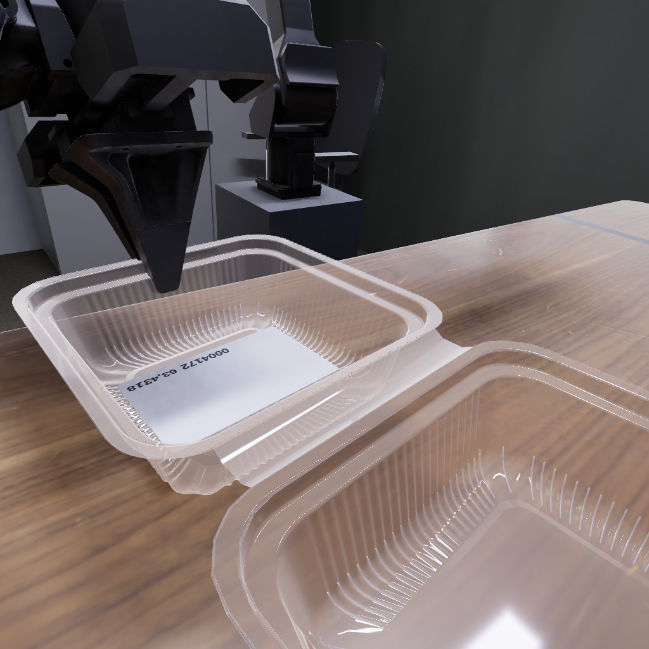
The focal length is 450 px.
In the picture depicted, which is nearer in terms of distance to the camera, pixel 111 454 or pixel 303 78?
pixel 111 454

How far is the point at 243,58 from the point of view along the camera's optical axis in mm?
155

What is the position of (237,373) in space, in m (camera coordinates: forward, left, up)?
(0.213, 0.041, -0.023)

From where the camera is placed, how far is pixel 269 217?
509 millimetres

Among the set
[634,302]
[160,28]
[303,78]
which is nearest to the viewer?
[160,28]

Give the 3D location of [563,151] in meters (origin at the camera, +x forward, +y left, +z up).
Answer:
(1.781, -0.942, 0.683)

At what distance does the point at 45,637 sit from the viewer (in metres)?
0.13

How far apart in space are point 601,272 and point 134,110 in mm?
402

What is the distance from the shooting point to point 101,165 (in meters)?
0.19

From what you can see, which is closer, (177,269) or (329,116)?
(177,269)

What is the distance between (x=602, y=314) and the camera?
1.104ft

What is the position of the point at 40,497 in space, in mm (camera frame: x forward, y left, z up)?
(167, 105, -64)

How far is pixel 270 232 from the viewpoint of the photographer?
0.52 meters

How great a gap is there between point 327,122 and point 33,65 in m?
0.41

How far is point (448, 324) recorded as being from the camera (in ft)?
1.00

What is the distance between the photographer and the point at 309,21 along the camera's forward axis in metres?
0.50

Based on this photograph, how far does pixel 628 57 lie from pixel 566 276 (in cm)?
168.2

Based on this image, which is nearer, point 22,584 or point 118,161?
point 22,584

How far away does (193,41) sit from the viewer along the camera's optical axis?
0.469 feet

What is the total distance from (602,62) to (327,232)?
5.418 feet

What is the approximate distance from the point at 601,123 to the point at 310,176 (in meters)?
1.62

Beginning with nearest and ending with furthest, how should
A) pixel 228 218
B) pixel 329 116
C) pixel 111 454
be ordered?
pixel 111 454 < pixel 329 116 < pixel 228 218

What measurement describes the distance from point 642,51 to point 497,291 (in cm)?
175.7
